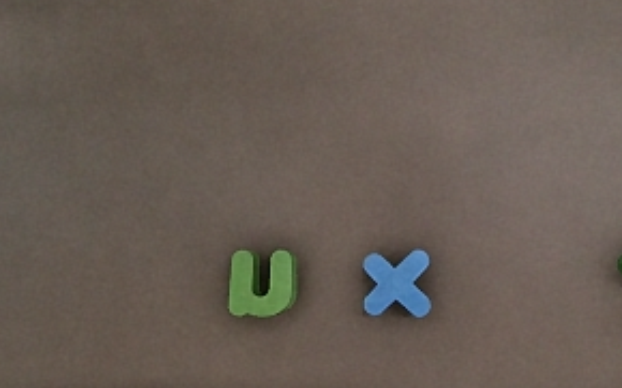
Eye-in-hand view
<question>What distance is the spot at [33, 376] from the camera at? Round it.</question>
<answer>22 cm.</answer>
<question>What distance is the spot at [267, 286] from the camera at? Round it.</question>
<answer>20 cm.</answer>
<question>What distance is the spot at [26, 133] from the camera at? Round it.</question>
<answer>24 cm.</answer>
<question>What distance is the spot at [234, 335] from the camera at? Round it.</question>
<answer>20 cm.</answer>
